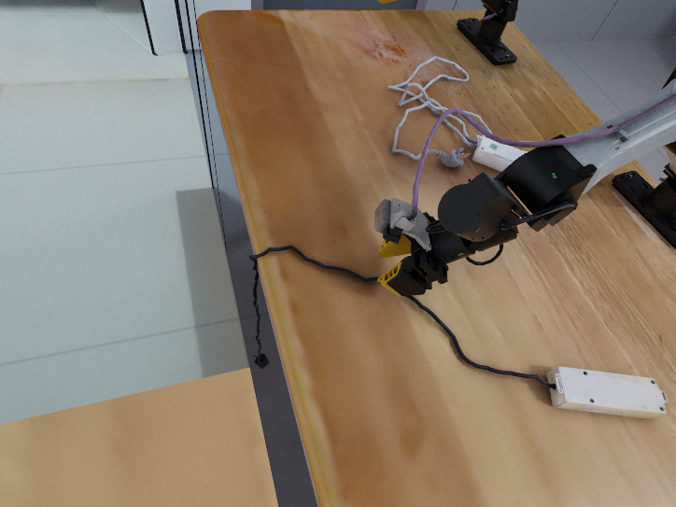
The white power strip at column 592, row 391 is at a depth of 593 mm.
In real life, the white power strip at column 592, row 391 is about 173 mm long.
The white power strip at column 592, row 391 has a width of 59 mm.
